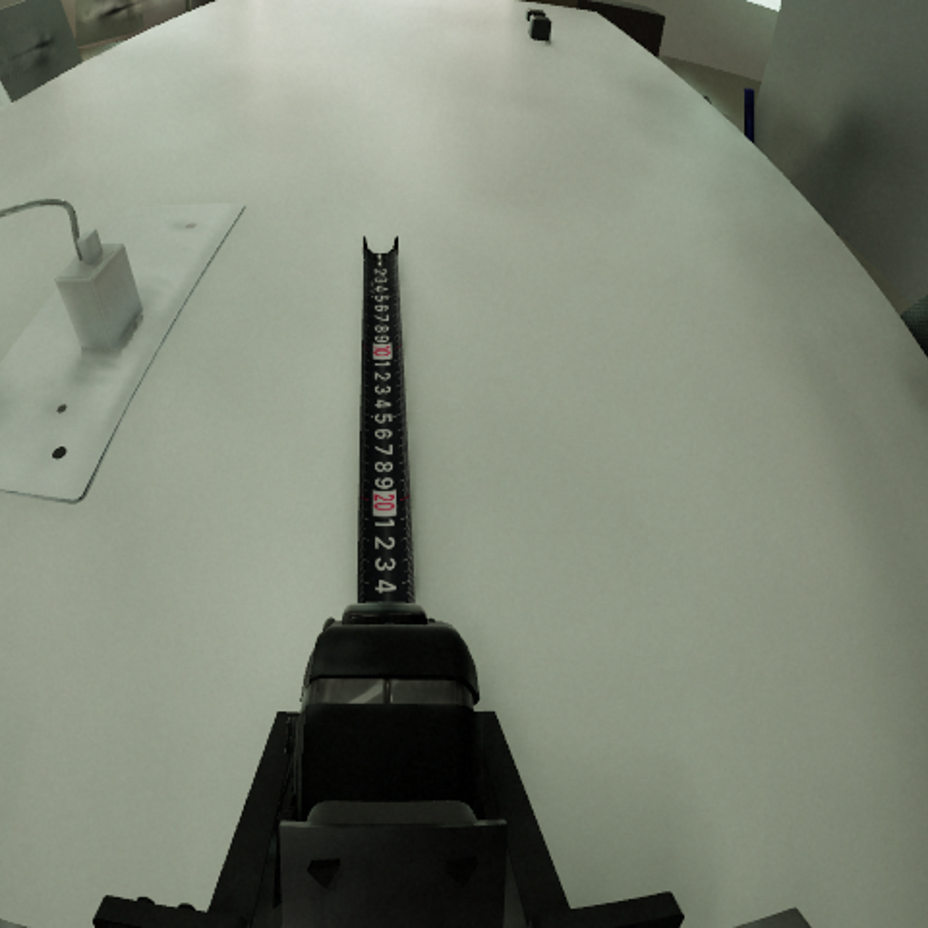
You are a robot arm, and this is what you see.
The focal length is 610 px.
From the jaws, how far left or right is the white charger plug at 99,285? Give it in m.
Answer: left: 0.158 metres
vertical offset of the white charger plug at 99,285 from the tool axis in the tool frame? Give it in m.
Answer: up: 0.160 metres
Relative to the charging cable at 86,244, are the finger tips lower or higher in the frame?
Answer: lower
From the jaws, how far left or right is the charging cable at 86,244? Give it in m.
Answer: left: 0.164 metres
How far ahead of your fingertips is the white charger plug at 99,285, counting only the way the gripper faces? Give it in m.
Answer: 0.169 metres
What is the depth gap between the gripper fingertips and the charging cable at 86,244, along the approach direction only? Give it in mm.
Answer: 161 millimetres
